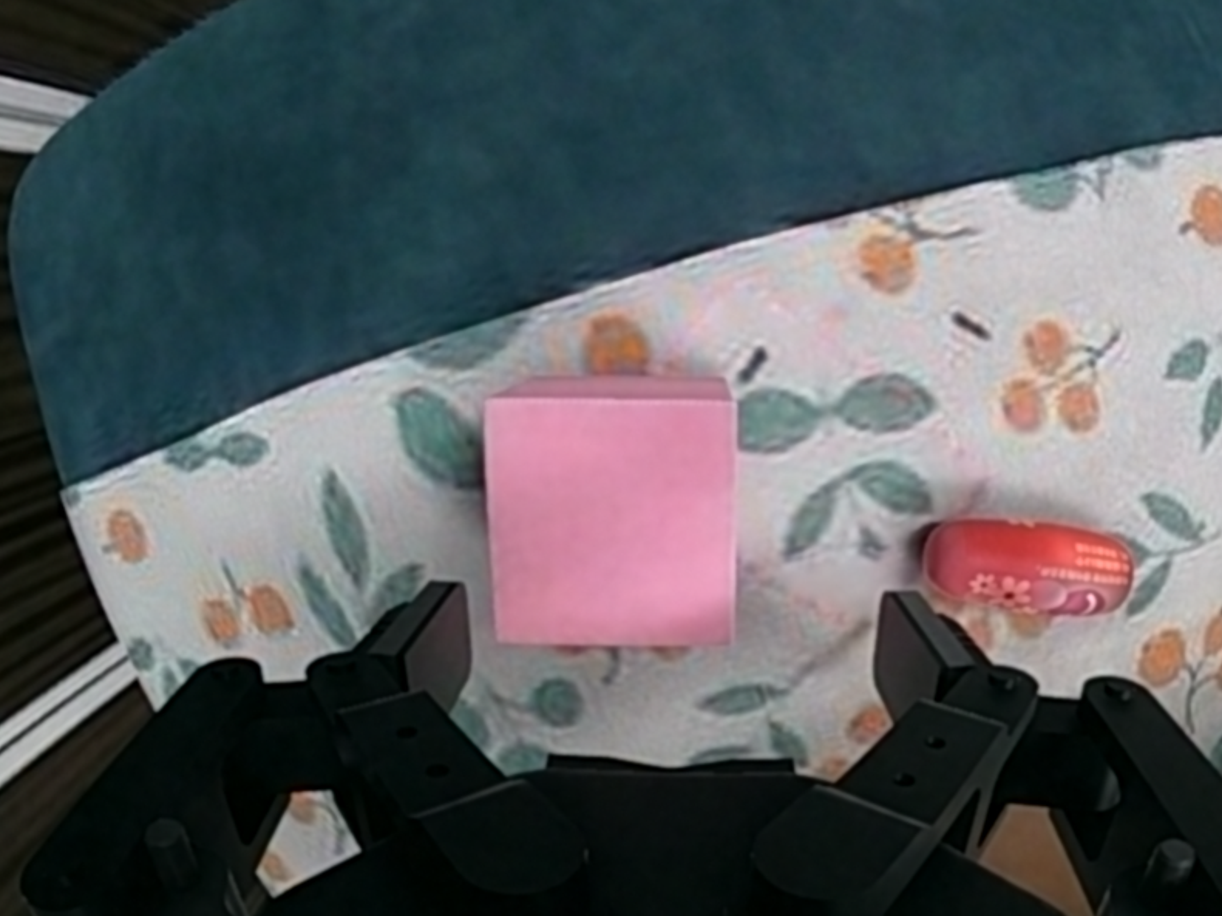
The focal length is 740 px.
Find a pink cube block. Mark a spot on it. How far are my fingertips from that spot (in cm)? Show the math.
Where the fingertips would meet: pixel (673, 620), depth: about 15.4 cm
Pink cube block: pixel (583, 527), depth: about 19.7 cm
Forward = object depth - fingertip depth = 19.7 - 15.4 = 4.3 cm
Right of the fingertips: about -2.5 cm
Down from the fingertips: about -1.6 cm
Straight-line distance = sqrt(forward^2 + right^2 + down^2) = sqrt(4.3^2 + (-2.5)^2 + (-1.6)^2) = 5.2 cm
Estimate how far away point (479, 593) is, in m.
0.268
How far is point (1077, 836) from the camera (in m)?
0.092
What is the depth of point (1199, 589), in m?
0.267
